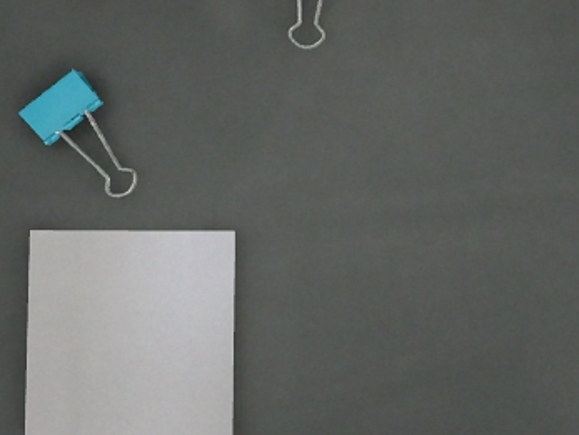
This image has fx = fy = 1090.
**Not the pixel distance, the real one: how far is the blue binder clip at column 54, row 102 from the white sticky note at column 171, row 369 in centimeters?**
10.0

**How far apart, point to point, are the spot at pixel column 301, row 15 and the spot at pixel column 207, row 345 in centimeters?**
11.9

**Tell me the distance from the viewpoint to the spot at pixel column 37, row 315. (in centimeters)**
38.7

